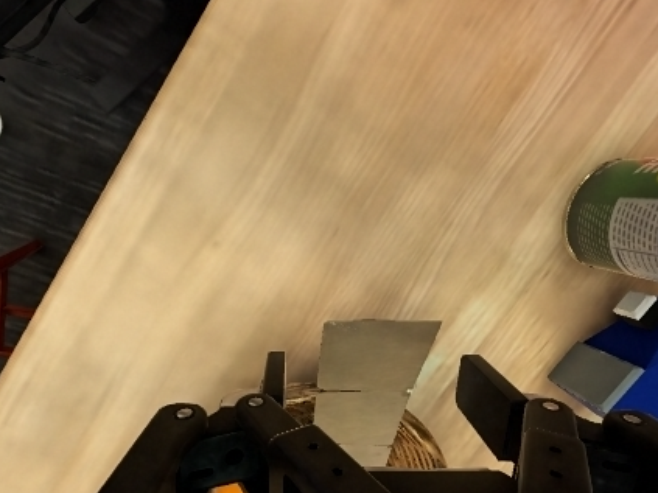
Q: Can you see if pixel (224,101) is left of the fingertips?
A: yes
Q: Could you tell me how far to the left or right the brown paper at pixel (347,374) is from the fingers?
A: left by 0.7 cm
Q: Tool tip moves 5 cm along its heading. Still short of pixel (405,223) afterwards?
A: yes
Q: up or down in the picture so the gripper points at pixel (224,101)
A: up
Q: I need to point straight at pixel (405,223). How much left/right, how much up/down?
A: right by 3.4 cm and up by 5.0 cm
